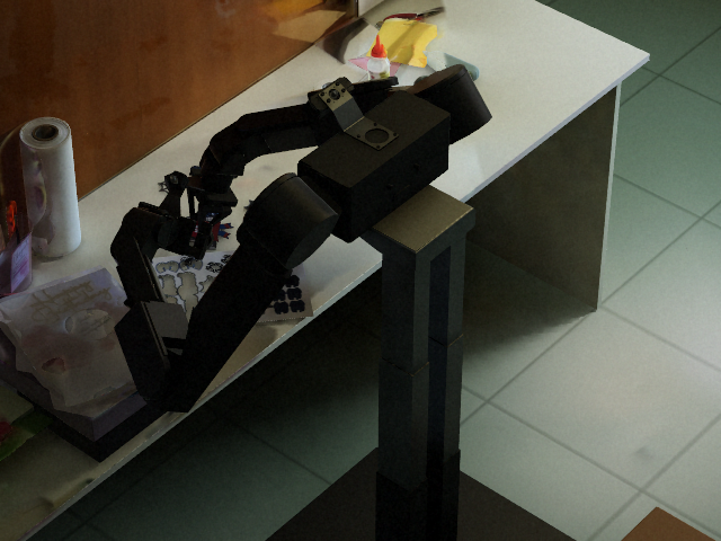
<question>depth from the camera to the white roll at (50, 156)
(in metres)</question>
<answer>around 4.20 meters</answer>
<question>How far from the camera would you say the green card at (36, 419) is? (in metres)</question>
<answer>around 3.95 meters</answer>
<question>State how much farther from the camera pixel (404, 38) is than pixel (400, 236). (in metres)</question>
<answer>around 1.15 meters</answer>
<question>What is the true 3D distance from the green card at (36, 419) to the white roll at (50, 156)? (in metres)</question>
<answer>around 0.53 meters</answer>
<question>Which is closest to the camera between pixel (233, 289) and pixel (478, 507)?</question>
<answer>pixel (233, 289)</answer>
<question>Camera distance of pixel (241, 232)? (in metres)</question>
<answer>around 3.67 meters</answer>
